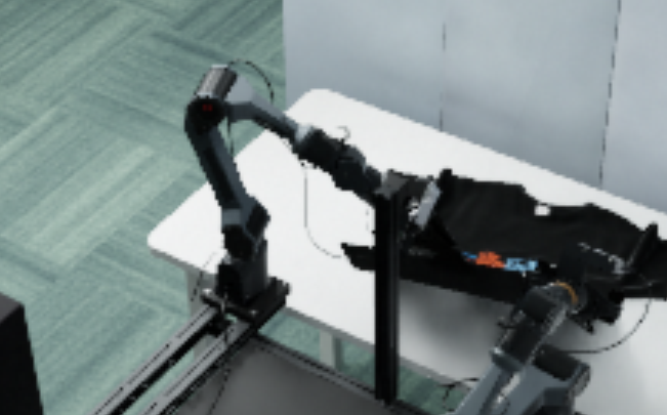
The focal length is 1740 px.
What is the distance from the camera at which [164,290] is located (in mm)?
4351

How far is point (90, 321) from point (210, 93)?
5.072 ft

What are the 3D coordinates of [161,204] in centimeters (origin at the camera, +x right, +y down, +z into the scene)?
(-45.6, -0.8, 461.3)

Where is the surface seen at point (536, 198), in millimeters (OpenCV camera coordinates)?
(396, -18, 3418)

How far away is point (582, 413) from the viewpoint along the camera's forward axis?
2971 mm

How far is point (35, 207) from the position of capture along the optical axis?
4.614 m

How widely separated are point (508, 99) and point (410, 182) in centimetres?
84.6

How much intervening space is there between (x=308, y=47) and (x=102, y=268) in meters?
0.972

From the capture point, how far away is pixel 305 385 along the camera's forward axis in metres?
3.014

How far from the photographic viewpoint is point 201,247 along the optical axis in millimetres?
3326

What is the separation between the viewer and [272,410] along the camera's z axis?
9.744 ft

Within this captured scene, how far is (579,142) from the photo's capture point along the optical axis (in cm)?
348.6

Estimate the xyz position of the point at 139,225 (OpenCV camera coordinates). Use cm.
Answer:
(-50.6, 4.8, 454.6)

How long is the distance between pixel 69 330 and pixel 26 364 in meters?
0.876

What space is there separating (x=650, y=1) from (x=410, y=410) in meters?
0.876

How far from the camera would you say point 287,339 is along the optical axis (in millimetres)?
4205

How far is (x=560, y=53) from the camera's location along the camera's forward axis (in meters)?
3.387
